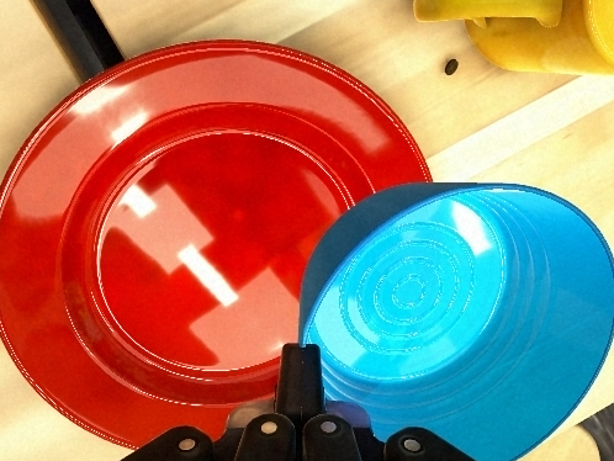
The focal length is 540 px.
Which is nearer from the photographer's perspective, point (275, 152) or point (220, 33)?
point (220, 33)

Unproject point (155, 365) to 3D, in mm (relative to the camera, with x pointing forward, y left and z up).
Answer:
(339, 95, -85)

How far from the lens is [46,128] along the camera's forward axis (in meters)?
0.258

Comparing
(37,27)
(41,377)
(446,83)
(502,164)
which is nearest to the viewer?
(37,27)

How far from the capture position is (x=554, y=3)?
0.241 meters

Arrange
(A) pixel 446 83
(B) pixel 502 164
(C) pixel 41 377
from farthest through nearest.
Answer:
(B) pixel 502 164, (A) pixel 446 83, (C) pixel 41 377

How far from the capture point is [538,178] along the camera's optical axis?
0.368 m

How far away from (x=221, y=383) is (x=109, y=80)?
0.662 ft

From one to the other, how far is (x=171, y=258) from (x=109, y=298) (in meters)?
0.044

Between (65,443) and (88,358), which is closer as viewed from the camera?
(88,358)

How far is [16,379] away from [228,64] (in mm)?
227

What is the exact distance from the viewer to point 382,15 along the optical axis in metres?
0.305

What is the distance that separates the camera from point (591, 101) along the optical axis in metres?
0.358

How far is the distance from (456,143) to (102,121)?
21.2 cm

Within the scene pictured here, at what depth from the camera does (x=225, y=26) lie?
0.287m

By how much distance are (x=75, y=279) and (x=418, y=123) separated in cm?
22.3

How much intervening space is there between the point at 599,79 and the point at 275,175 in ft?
0.739

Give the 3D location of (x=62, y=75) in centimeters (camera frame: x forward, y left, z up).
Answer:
(27.5, 12.6, 8.0)

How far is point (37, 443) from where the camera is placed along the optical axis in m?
0.343

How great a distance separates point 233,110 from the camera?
0.289 meters

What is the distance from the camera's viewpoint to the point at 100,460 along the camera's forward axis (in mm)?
359

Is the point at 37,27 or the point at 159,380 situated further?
the point at 159,380

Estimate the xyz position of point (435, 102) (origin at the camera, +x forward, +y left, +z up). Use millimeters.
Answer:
(331, -80, 79)
